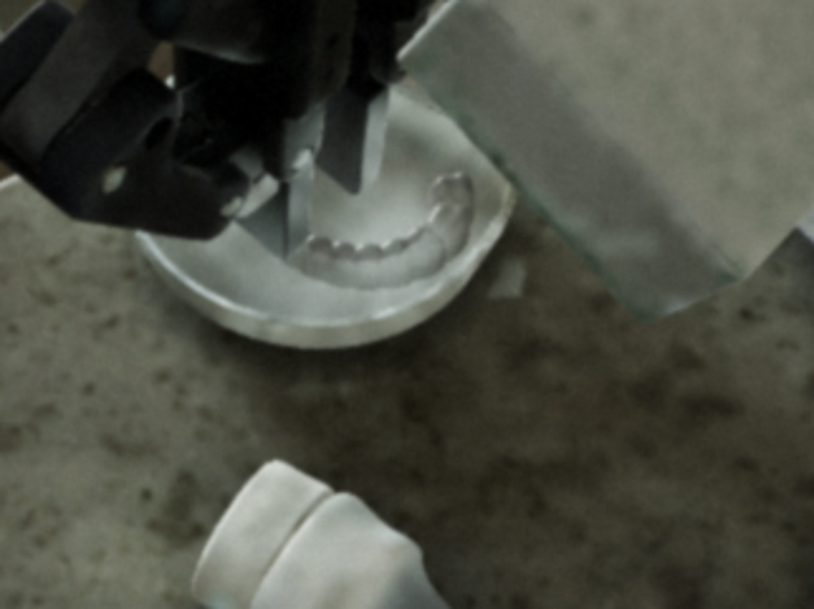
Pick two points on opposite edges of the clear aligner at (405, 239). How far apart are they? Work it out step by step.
Actual span ≈ 3.8 cm
Opposite edges: (313, 279), (475, 210)
Span in pixels = √((475 − 313)² + (279 − 210)²) = 176 px
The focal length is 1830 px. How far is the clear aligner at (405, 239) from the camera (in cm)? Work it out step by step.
Depth = focal length × actual span ÷ span in pixels = 1830 × 3.8 ÷ 176 = 39.5 cm
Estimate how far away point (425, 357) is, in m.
0.382
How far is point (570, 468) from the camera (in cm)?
36.9
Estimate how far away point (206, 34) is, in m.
0.268
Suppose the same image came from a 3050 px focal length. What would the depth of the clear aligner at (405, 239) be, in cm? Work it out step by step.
Depth = focal length × actual span ÷ span in pixels = 3050 × 3.8 ÷ 176 = 65.9 cm
